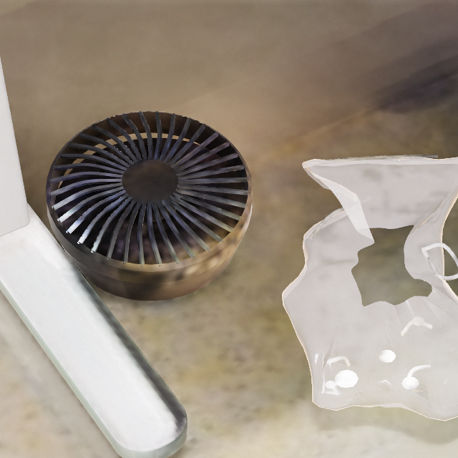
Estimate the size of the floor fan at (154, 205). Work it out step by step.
True span ≈ 20.4 cm
Edge pixels: (46, 205), (251, 205)
Span in the image = 251 − 46 = 205 px
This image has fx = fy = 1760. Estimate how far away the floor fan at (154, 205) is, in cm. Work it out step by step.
Depth = focal length × true span ÷ span in the image = 1760 × 20.4 ÷ 205 = 175.1 cm
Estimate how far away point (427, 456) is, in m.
1.641
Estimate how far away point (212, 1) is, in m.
2.111
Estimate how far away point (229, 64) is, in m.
2.030
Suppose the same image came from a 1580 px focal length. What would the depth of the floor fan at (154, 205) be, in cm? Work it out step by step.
Depth = focal length × true span ÷ span in the image = 1580 × 20.4 ÷ 205 = 157.2 cm
